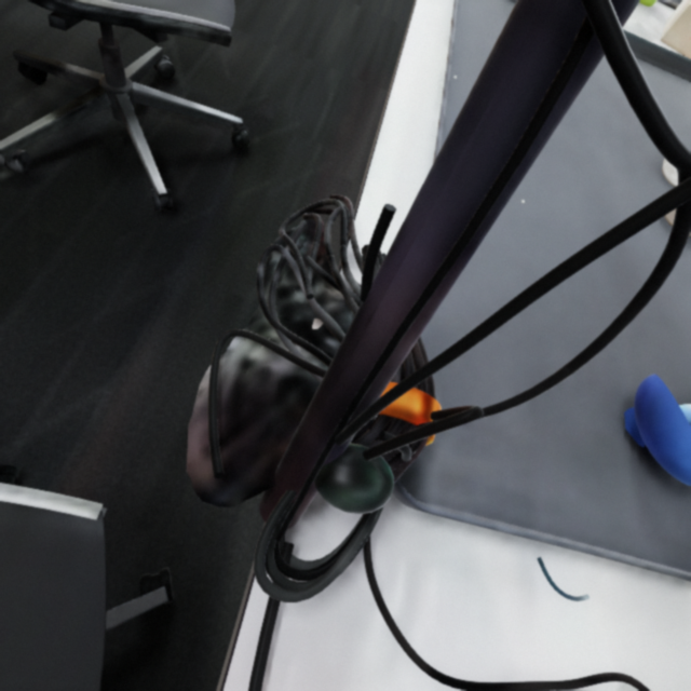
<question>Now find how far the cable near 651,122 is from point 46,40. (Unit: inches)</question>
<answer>77.5 in</answer>
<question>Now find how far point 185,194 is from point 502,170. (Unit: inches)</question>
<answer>53.4 in</answer>
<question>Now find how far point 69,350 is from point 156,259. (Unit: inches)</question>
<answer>12.6 in</answer>
